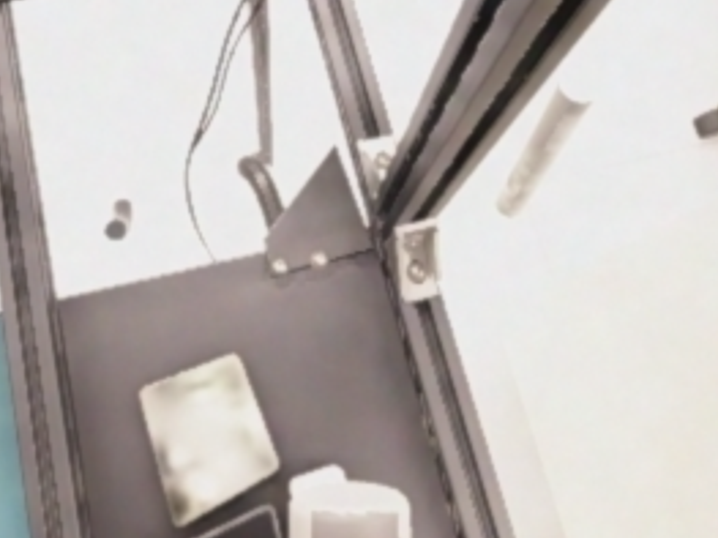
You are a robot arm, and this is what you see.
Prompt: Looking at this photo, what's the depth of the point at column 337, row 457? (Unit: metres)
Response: 0.316

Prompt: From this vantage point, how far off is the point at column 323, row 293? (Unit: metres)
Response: 0.330

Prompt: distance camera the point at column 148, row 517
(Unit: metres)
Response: 0.302

